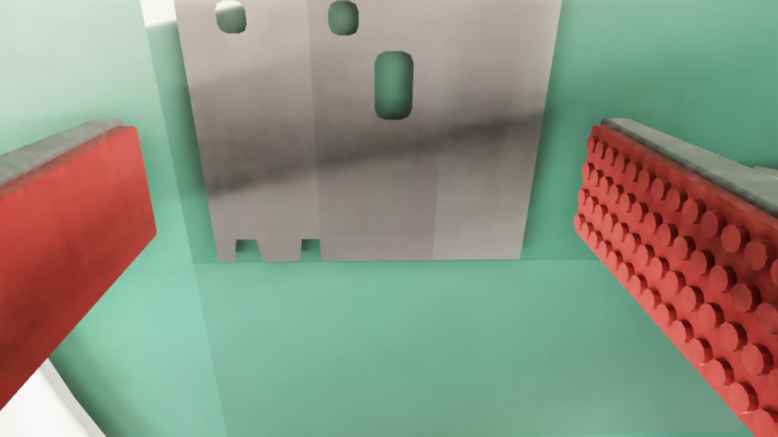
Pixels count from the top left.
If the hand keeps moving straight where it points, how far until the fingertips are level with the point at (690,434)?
14 millimeters.
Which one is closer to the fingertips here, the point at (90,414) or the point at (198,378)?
The point at (198,378).
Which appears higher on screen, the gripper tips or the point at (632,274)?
The gripper tips.
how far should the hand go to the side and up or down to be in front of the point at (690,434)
99 millimeters to the right and 94 millimeters down.
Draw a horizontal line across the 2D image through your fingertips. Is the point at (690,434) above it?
No.
